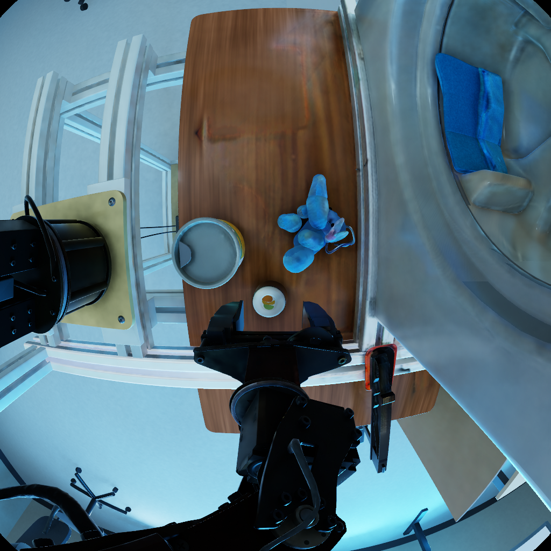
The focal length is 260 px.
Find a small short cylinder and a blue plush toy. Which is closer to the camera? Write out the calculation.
Small short cylinder: at (266, 300), depth ≈ 26.6 cm
Blue plush toy: at (332, 226), depth ≈ 23.8 cm
Compare the depths: 23.8 < 26.6
Closer to the camera: blue plush toy
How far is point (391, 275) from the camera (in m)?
0.21
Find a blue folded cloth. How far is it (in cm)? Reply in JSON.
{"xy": [478, 99], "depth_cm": 14.1}
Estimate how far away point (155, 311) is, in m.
0.31
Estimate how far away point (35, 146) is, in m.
0.21
